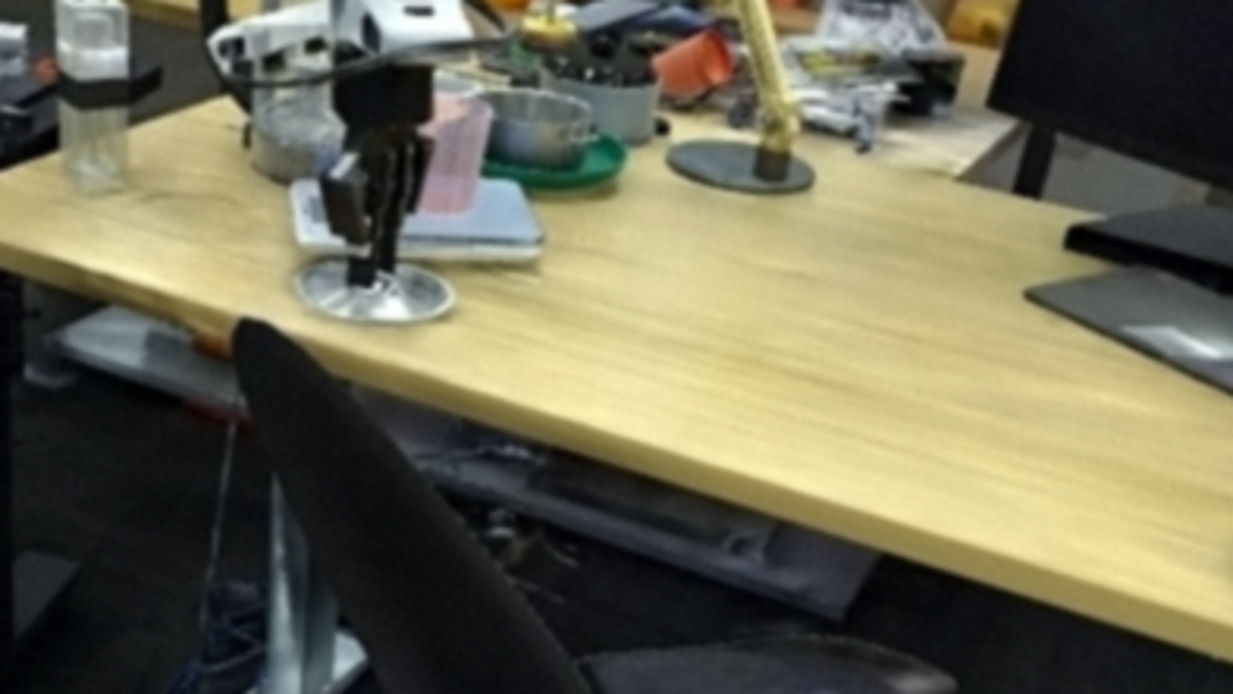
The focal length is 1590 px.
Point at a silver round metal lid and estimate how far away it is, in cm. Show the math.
Position in the image: (396, 309)
Edges: (298, 293), (454, 293)
Apparent span = 454 - 298 = 156 px
Actual span ~ 11.8 cm
Distance from the camera = focal length * actual span / apparent span = 1590 * 11.8 / 156 = 120.3 cm
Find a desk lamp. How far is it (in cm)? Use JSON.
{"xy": [738, 164], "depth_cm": 157.1}
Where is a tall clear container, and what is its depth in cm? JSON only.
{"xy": [95, 161], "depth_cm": 133.2}
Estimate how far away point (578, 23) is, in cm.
229.6
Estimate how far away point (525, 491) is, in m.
2.518
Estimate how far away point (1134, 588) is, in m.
0.944
